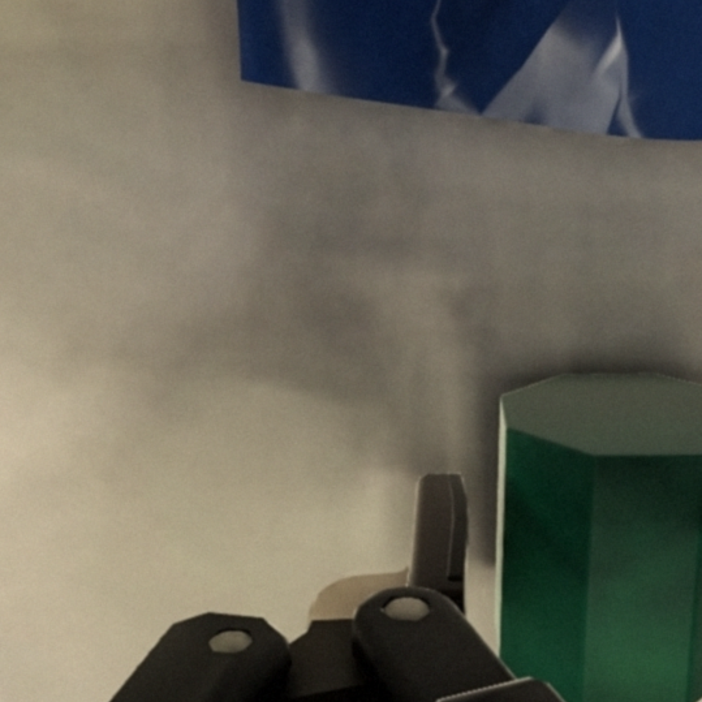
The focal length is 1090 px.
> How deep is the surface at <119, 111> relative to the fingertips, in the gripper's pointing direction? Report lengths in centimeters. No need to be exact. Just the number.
2
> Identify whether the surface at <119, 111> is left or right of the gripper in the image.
left
